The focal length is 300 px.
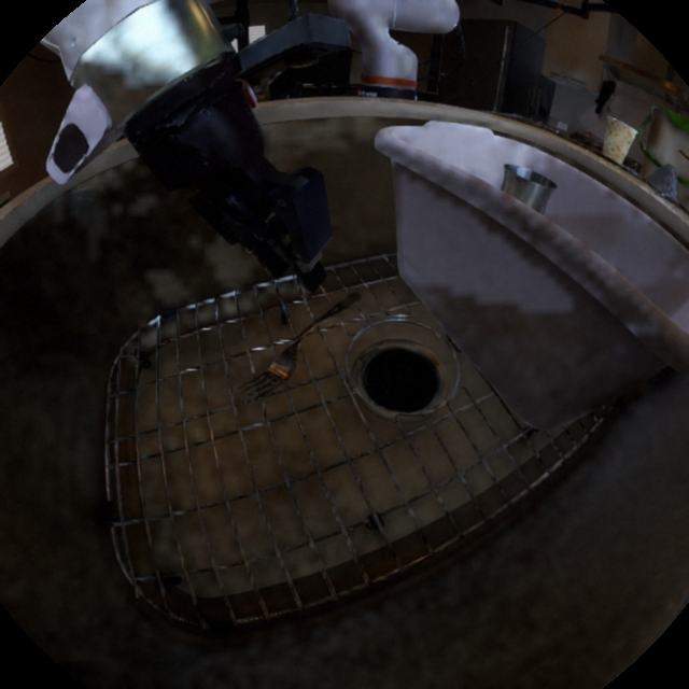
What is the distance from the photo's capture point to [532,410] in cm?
22.3

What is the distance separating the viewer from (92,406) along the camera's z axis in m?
0.237

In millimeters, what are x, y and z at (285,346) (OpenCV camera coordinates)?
(-71, 2, 352)

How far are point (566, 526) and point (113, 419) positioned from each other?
0.423 meters

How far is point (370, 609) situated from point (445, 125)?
0.497 meters

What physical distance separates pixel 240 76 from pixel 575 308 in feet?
0.920

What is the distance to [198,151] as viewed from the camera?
0.388 feet

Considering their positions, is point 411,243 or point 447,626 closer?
point 447,626

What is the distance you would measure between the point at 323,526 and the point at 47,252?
385 mm

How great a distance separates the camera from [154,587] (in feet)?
0.543

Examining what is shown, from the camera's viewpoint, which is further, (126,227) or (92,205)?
(126,227)

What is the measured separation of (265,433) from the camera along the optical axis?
11.03 inches

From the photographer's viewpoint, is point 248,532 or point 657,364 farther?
point 248,532

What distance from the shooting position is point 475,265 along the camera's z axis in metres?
0.221

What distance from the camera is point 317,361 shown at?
0.341 m

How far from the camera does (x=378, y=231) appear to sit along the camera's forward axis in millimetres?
410

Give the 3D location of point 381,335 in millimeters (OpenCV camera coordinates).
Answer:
(47, -11, 370)
